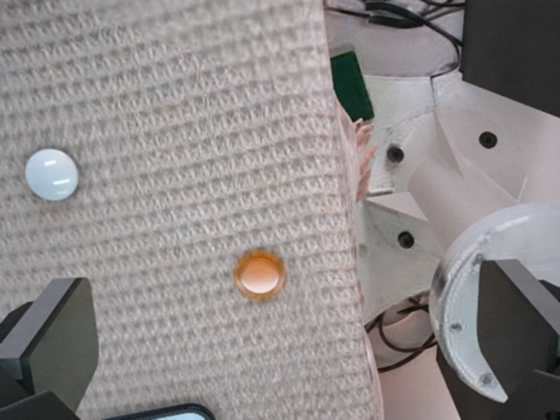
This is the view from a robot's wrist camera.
**Work out how far the small orange disc at (255, 283) is from the camera's viewpoint. Use centimetres.**
38.1 cm

**Depth of the spot at (482, 69) from the viewer? Use centimetres.**
92.7 cm

**Quick one: depth of the glossy white disc at (48, 182)? Use centimetres.**
36.3 cm

**The spot at (517, 63) and the spot at (34, 354): which of them is farther from the lens?**
The spot at (517, 63)

**how far behind the spot at (553, 396), depth-wise, is the spot at (65, 320)? Use centimetres.**
4.6 cm

**From this vantage point, how far off is the spot at (23, 309)? Use centimetres.**
13.6 cm

**Say the depth of the spot at (515, 338). Use centimetres.**
12.4 cm

